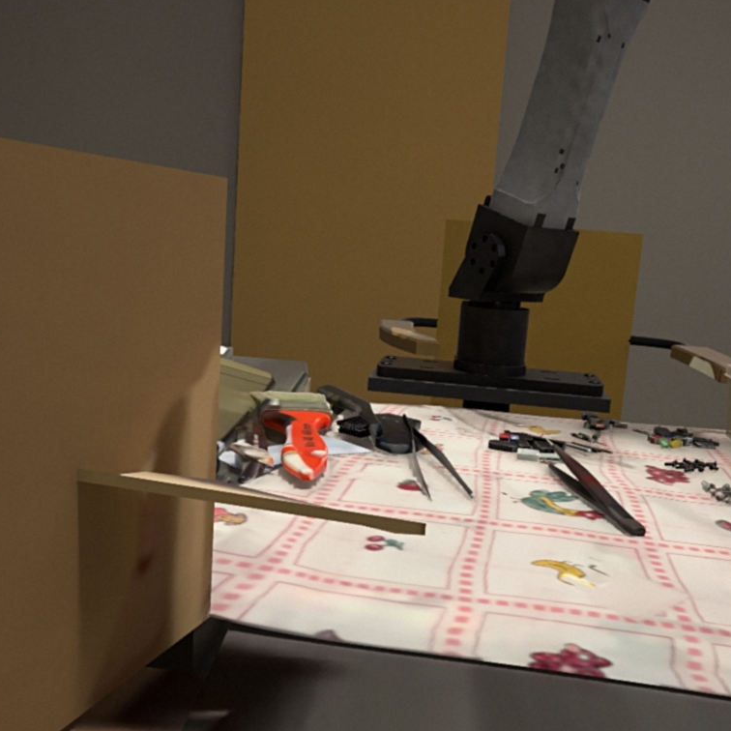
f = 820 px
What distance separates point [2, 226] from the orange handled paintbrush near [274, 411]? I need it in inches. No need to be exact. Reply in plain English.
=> My estimate is 14 in.
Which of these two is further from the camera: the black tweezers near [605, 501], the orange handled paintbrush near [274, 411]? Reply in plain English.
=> Probably the orange handled paintbrush.
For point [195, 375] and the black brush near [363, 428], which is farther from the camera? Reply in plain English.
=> I'd go with the black brush near [363, 428].
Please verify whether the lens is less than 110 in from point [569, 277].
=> yes
